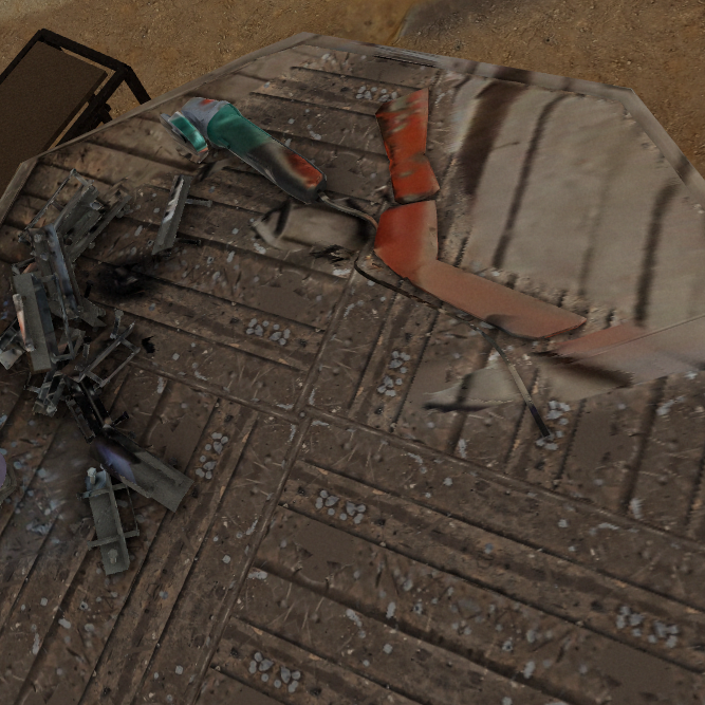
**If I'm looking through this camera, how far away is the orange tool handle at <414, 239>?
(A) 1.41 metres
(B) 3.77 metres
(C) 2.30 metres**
(A)

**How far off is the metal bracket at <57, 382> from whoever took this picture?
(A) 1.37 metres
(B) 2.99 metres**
(A)

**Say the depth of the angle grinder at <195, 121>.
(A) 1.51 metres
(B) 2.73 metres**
(A)

